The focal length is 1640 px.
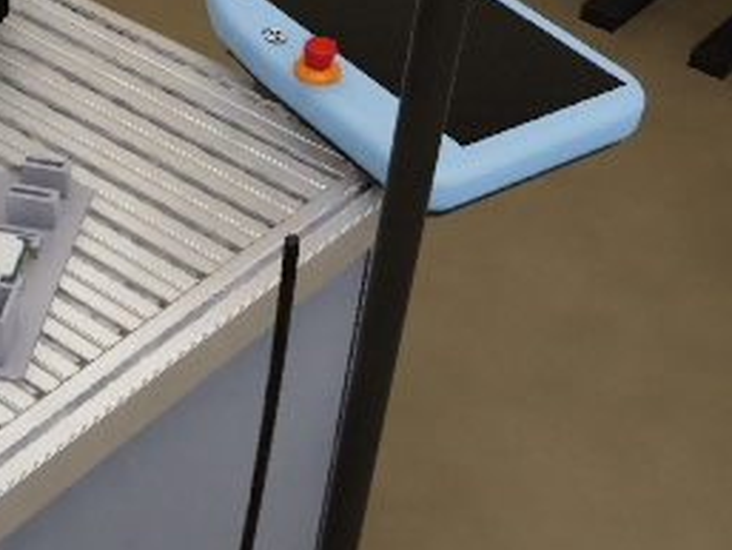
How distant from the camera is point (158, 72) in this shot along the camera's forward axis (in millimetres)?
1307

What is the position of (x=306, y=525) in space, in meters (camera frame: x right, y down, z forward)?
(-0.053, 0.221, 1.447)

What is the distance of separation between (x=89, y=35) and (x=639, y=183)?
5.065ft

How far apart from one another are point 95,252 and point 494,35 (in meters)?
0.392

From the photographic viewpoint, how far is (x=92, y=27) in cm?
134.8

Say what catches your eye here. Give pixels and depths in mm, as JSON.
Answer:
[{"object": "silver cpu", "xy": [9, 249], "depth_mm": 1084}]

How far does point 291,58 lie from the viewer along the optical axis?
49.73 inches

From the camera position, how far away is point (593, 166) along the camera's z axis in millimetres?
2751

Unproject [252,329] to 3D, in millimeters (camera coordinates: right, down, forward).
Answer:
(-78, 37, 1126)

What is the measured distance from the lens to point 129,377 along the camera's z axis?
40.61 inches

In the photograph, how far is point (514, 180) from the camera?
4.007 feet

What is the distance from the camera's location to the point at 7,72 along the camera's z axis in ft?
4.200

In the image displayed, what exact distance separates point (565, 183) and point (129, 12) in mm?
848

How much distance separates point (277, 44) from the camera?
1.276 m
